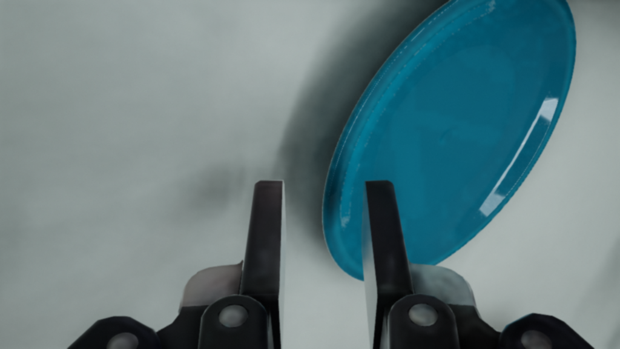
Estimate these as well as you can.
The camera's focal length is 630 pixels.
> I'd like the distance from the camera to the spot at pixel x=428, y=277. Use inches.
4.9 inches.
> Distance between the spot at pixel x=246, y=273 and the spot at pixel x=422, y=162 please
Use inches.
3.3 inches.
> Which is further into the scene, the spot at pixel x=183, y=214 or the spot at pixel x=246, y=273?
The spot at pixel x=183, y=214.
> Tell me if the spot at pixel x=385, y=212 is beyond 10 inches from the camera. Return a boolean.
False
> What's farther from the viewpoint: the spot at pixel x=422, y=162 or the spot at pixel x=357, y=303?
The spot at pixel x=357, y=303.
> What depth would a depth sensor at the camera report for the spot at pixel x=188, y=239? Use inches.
6.4 inches.
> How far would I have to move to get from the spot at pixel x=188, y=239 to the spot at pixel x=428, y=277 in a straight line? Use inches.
2.6 inches.
